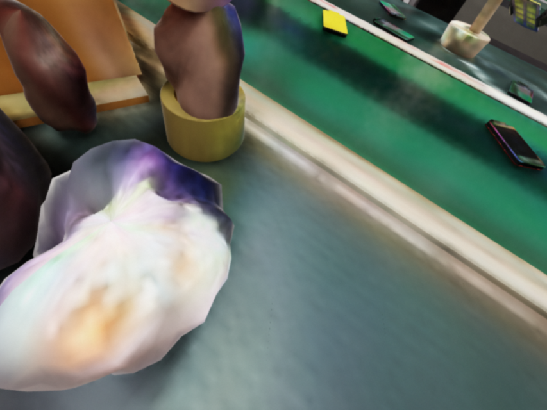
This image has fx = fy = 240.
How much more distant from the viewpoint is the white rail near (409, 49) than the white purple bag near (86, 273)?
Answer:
Close to 44.4 centimeters.
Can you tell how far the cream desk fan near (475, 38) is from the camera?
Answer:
It's about 56.7 centimeters away.
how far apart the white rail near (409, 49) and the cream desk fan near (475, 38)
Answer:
Looks like 19.1 centimeters.
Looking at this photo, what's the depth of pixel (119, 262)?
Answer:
Estimated at 8.3 centimeters.
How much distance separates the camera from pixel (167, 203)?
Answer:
The camera is 10.9 centimeters from pixel (167, 203).
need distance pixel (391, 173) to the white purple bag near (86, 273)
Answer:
Around 28.8 centimeters, point to point.
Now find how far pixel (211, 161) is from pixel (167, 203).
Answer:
About 12.8 centimeters apart.
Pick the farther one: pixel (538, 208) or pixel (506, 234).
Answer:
Pixel (538, 208), it's more distant.
